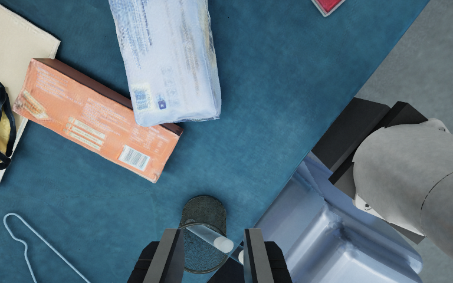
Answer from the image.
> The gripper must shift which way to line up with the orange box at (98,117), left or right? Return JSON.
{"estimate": "left"}
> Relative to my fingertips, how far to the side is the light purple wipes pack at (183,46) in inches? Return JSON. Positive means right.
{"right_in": -1.7}
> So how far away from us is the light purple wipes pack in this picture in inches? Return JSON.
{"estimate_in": 11.7}
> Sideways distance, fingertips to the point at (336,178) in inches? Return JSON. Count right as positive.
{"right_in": 7.6}
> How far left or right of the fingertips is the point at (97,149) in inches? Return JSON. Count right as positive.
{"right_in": -7.5}
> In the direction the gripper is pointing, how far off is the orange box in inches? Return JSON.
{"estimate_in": 11.0}
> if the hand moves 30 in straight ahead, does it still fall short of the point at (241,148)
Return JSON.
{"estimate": false}
